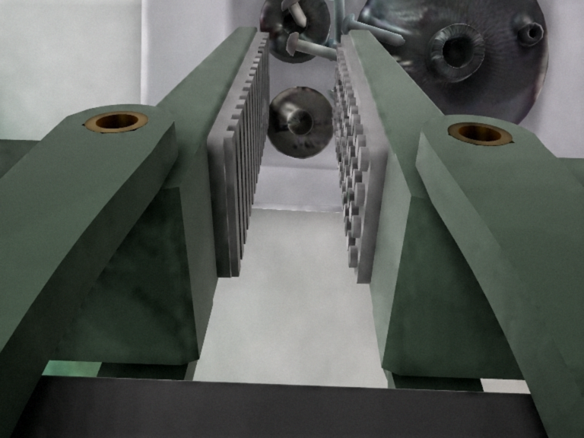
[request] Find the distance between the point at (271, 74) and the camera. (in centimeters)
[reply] 13
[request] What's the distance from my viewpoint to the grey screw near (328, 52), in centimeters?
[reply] 12
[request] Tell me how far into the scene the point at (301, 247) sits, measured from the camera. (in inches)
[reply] 5
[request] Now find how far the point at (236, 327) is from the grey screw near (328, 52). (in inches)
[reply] 3
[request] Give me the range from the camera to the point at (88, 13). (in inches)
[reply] 5
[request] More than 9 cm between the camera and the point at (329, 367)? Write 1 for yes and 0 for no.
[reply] 1
